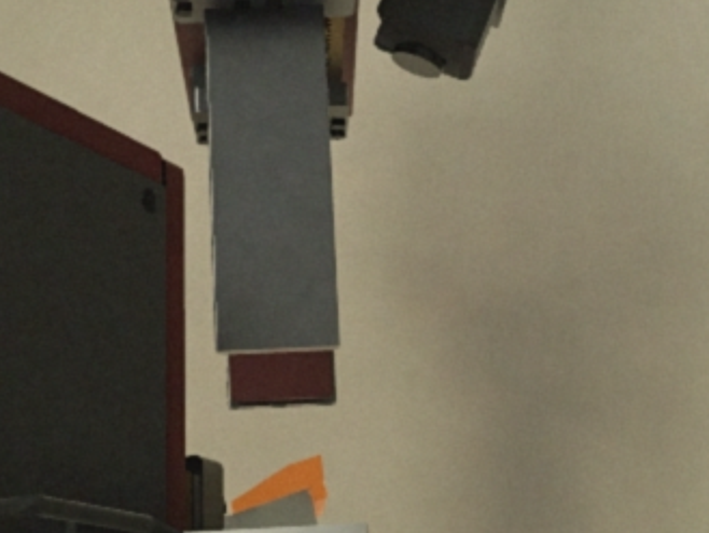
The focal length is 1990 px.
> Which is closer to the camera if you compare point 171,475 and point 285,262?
Point 171,475.
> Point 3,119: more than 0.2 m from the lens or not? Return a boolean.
True
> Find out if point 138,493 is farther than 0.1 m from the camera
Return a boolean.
True
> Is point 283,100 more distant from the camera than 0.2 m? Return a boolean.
True
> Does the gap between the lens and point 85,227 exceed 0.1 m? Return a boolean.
True
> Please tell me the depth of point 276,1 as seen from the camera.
About 0.405 m.
